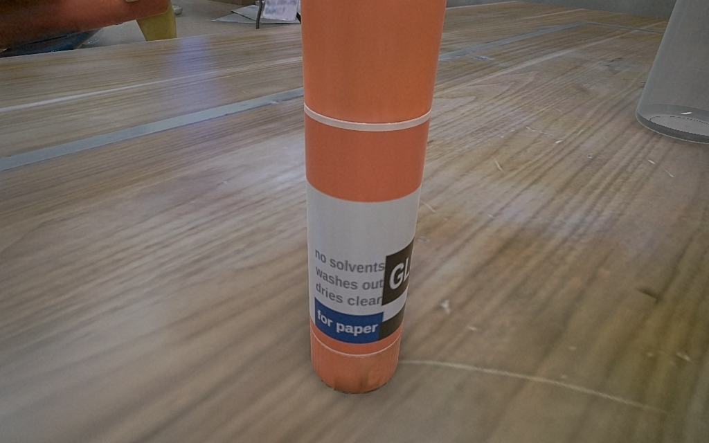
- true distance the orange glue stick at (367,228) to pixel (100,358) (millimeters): 94
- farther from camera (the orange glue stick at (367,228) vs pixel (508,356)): pixel (508,356)
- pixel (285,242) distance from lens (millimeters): 179
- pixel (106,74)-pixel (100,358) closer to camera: pixel (100,358)
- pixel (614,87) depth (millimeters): 405
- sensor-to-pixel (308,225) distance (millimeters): 101
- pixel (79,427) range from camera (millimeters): 109
